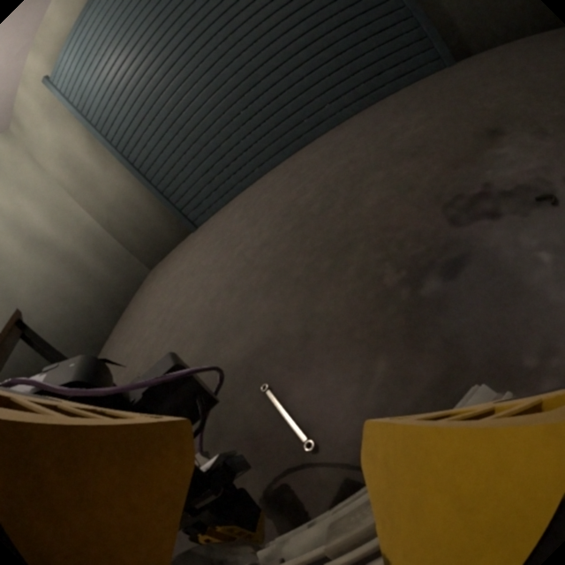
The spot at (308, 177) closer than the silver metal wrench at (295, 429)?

Nope

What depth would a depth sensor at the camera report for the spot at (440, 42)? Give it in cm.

91.7 cm

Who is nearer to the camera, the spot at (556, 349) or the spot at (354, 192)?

The spot at (556, 349)

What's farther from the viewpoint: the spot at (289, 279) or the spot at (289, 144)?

The spot at (289, 144)

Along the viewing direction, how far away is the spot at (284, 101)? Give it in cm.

145.4 cm

